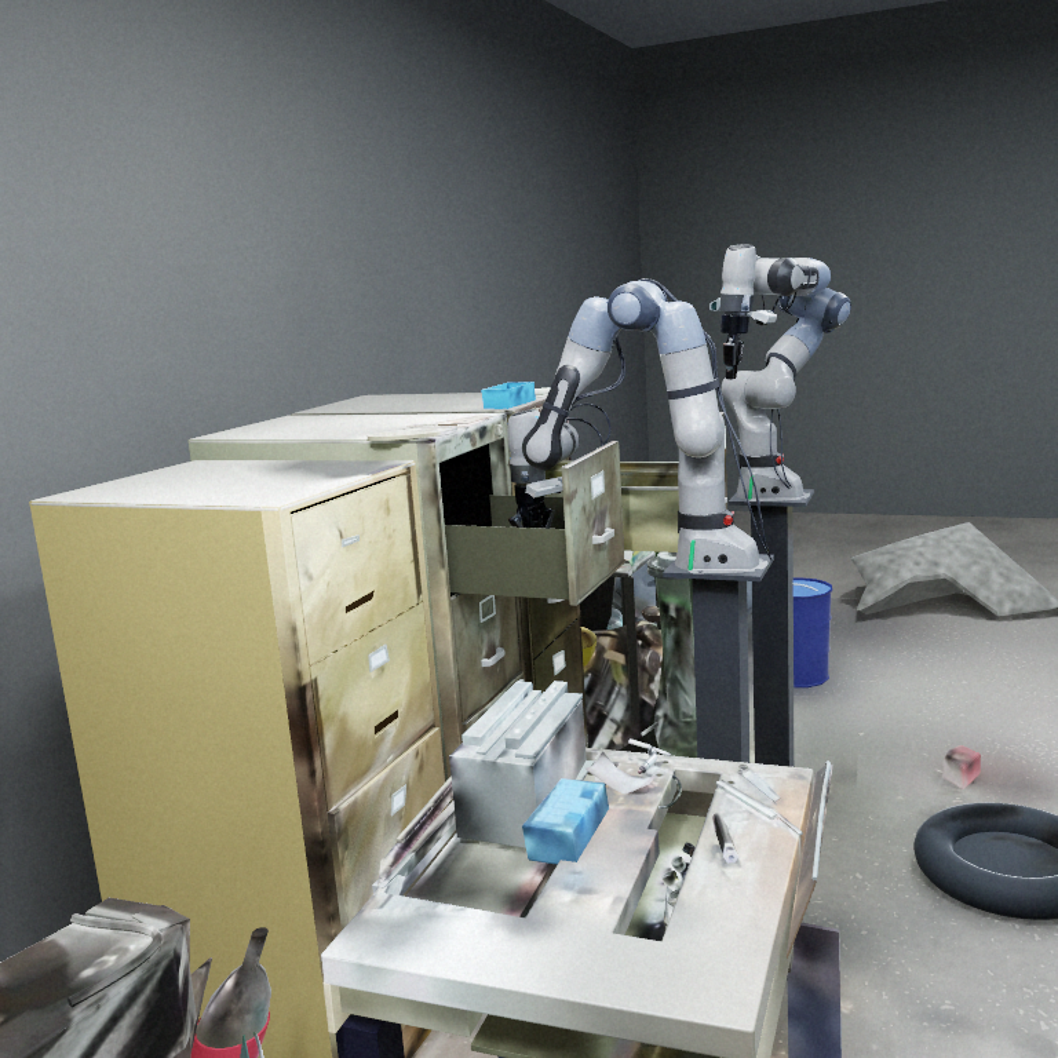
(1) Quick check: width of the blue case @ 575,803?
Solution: roughly 0.3 feet
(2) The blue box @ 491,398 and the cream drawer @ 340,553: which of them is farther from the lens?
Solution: the blue box
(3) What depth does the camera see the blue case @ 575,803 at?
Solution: roughly 5.8 feet
